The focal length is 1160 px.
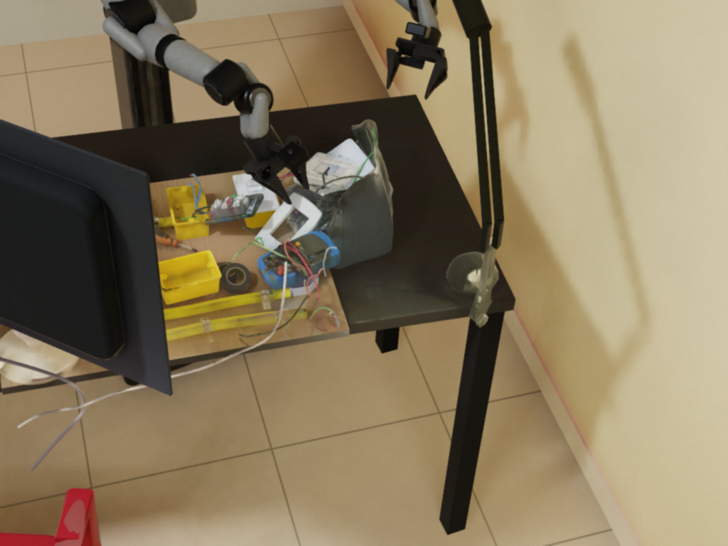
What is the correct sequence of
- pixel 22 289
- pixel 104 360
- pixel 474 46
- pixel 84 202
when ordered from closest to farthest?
1. pixel 84 202
2. pixel 22 289
3. pixel 104 360
4. pixel 474 46

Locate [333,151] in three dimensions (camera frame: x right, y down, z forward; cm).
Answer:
(-6.0, -23.9, 228.1)

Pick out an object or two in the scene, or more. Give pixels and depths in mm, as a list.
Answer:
- white blank plate [352,148]: 2264 mm
- larger black tape roll [228,284]: 2056 mm
- black switch module [234,207]: 2105 mm
- empty yellow outlet box [203,273]: 2099 mm

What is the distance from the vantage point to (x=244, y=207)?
211.3 cm

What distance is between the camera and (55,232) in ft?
4.91

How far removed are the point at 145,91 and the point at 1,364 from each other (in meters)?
0.94

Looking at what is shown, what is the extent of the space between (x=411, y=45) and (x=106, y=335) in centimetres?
105.3

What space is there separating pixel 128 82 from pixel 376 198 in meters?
0.82

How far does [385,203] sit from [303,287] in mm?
222

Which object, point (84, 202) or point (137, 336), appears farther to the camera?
point (137, 336)

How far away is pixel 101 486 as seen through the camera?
8.909 ft

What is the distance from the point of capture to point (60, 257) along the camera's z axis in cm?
152.7

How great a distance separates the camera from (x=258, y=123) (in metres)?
2.04

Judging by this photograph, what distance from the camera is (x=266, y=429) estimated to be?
2851 mm

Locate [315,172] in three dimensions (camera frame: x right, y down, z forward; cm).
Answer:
(-9.4, -19.5, 224.5)

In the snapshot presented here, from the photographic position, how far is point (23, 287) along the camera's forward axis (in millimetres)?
1618

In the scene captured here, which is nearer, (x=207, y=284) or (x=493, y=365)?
(x=207, y=284)

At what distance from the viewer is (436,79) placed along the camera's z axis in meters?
2.39
